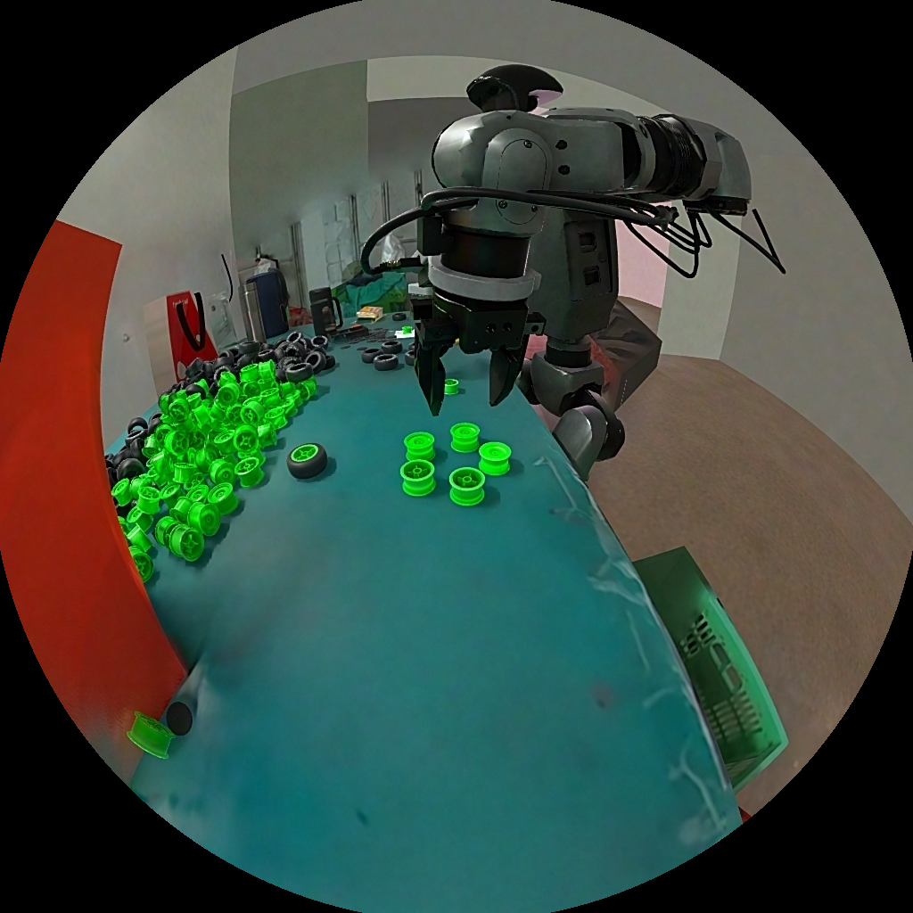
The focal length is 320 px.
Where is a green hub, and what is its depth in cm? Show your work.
Location: (470, 496)
Edge pixels: (467, 467), (467, 505)
Size in pixels = 505 - 467 = 38 px
Real size ≈ 3.8 cm
Depth = focal length × real size / size in pixels = 320 × 3.8 / 38 = 32.0 cm
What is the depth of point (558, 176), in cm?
11.1
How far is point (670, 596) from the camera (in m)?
0.601
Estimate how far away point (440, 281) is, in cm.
15.4
